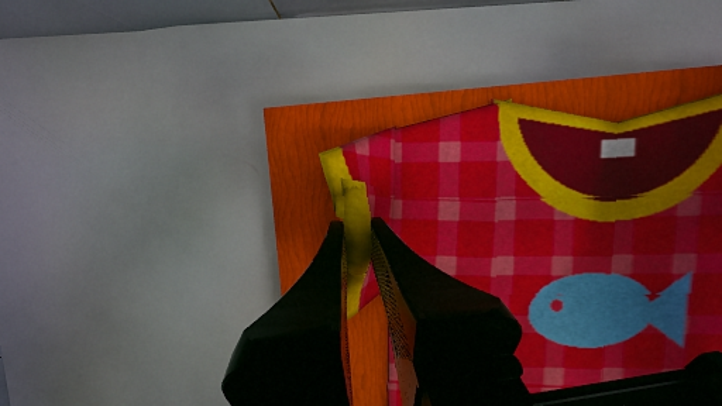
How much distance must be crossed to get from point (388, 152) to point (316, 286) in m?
0.115

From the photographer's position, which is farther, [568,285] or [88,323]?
[88,323]

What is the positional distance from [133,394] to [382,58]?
1.710 ft

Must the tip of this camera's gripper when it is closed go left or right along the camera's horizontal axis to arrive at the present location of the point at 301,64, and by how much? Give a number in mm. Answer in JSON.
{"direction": "left", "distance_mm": 64}

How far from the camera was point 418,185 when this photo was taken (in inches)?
6.71

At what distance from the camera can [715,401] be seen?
0.169 ft

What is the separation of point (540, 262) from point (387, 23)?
0.881ft

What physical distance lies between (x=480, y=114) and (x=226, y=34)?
284mm

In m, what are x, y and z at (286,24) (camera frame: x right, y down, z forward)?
(-0.081, -0.195, 0.261)

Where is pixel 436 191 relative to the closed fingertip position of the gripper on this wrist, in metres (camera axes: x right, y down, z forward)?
(0.056, -0.024, 0.051)

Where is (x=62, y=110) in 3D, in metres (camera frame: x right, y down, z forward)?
(-0.358, -0.111, 0.286)

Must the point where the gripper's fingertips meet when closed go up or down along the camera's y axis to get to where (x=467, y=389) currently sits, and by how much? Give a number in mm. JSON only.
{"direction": "down", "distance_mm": 28}

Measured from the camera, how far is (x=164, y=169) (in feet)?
0.932

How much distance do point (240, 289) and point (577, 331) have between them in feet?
1.068

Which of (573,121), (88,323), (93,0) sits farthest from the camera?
(88,323)

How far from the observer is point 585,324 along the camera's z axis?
0.171 m

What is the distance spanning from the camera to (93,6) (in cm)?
23.3

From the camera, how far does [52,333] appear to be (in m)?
0.312

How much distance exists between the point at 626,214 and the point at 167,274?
0.449 metres

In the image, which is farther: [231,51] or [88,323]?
[88,323]

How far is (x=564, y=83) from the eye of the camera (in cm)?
16.3

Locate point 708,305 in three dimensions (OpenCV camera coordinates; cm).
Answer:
(24.0, 7.1, 16.5)

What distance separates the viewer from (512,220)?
0.553 ft

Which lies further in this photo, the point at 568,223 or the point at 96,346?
the point at 96,346

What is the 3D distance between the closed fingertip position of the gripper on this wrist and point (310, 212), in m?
0.073

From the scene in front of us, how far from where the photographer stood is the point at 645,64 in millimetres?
242

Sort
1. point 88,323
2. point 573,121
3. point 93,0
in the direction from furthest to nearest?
point 88,323 → point 93,0 → point 573,121
